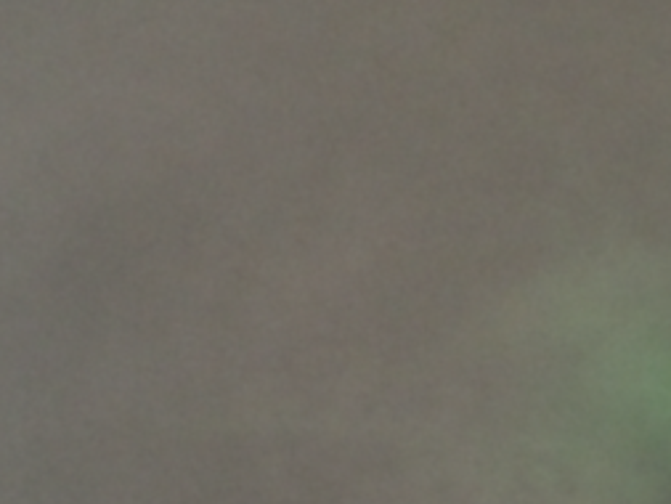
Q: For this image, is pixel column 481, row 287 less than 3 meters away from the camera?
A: yes
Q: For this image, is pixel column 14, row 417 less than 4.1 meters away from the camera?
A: yes
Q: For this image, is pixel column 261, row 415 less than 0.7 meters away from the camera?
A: no
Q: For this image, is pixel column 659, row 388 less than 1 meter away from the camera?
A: no
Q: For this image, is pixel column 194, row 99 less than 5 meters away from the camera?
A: yes
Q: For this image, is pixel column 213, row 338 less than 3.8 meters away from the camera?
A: yes
